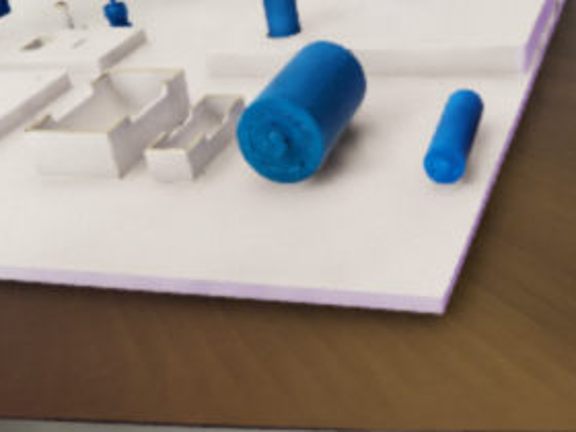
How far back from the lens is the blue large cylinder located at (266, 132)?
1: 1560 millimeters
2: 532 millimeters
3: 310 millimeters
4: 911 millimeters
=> 3
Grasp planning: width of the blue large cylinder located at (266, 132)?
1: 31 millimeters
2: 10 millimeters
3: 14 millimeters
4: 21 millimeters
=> 1
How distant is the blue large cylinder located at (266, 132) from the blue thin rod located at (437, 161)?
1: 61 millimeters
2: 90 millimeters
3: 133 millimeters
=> 1
